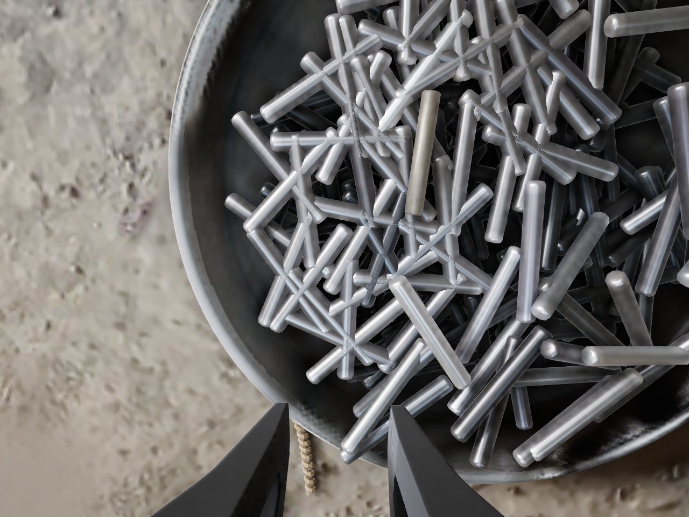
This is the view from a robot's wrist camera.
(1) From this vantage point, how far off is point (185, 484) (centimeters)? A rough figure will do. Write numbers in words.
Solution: twenty-five centimetres
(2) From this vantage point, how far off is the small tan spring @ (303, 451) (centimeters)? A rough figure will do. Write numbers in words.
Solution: twenty-three centimetres
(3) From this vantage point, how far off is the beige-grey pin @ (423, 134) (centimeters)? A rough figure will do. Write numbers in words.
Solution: seventeen centimetres
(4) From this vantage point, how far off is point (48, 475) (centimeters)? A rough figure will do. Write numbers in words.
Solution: twenty-five centimetres
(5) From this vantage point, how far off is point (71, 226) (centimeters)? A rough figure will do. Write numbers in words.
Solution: twenty-two centimetres
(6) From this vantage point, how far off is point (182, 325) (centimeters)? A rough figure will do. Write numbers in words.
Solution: twenty-three centimetres
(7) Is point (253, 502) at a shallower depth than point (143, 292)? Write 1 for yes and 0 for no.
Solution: 1
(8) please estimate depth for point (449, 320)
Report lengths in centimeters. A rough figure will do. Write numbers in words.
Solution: twenty-two centimetres
